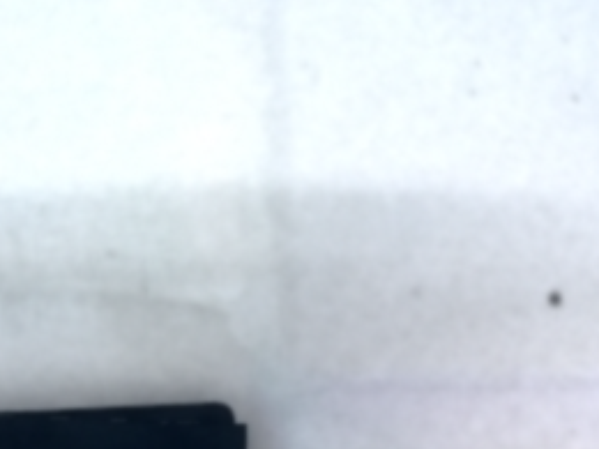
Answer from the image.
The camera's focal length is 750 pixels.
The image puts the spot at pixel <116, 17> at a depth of 0.116 meters.
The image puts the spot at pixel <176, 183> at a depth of 0.114 meters.
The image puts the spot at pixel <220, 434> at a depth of 0.105 meters.
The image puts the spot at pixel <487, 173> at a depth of 0.118 meters.
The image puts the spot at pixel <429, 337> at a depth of 0.115 meters.
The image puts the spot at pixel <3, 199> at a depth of 0.112 meters.
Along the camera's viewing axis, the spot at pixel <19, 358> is 0.109 meters out.
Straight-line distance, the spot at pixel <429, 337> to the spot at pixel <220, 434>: 0.036 meters.
